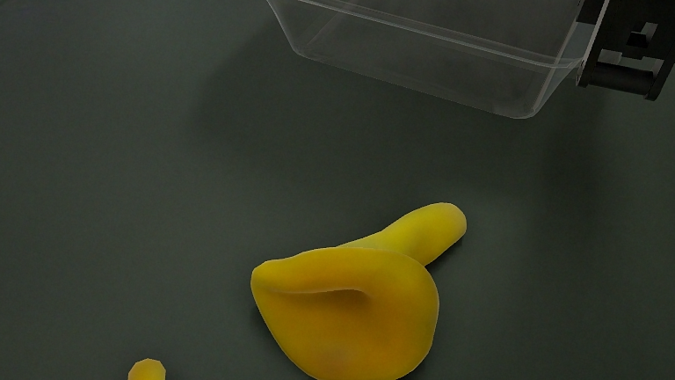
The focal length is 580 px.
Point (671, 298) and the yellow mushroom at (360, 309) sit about 8.9 cm from each other.
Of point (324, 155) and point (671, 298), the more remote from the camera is point (324, 155).
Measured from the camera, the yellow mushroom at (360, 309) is 14.3 cm away.
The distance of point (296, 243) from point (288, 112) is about 5.6 cm.
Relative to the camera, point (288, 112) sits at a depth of 20.5 cm.
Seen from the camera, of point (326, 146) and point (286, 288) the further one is point (326, 146).
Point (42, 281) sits 15.8 cm from the camera.
